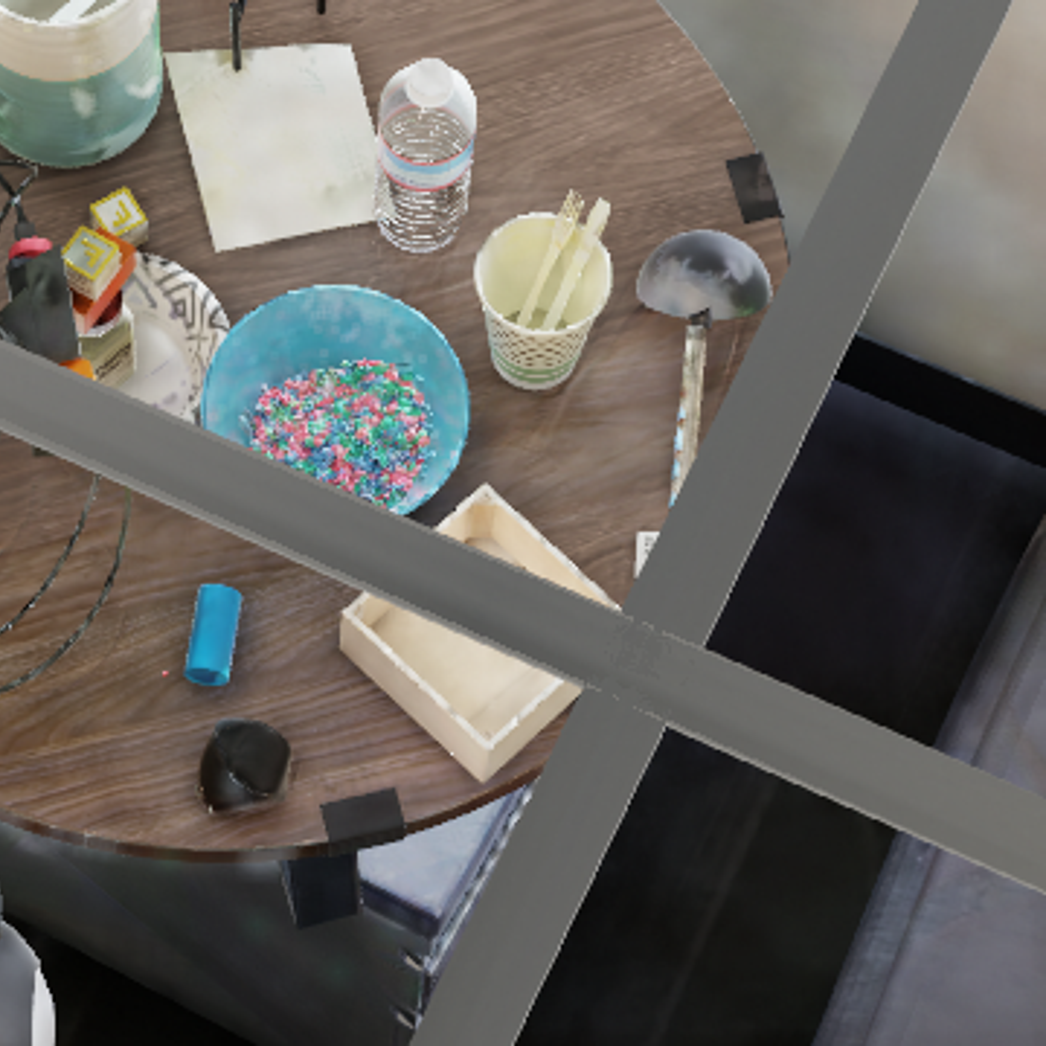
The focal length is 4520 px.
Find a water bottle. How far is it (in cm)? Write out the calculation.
Pixel: (416, 207)
Edges: (374, 157), (470, 163)
Apparent size = √((470 - 374)² + (163 - 157)²) = 96 px
True size ≈ 6.3 cm
Depth = focal length × true size / apparent size = 4520 × 6.3 / 96 = 296.6 cm
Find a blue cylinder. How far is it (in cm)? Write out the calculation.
Pixel: (204, 646)
Edges: (204, 685), (221, 584)
Apparent size = √((221 - 204)² + (685 - 584)²) = 102 px
True size ≈ 6.7 cm
Depth = focal length × true size / apparent size = 4520 × 6.7 / 102 = 296.9 cm
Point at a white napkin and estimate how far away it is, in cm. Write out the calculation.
Pixel: (286, 158)
Edges: (260, 49), (297, 234)
Apparent size = √((297 - 260)² + (234 - 49)²) = 189 px
True size ≈ 13.2 cm
Depth = focal length × true size / apparent size = 4520 × 13.2 / 189 = 315.7 cm
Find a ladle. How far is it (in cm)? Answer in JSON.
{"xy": [704, 257], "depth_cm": 298.5}
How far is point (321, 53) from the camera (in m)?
3.090
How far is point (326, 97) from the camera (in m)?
3.083
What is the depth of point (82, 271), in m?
2.880
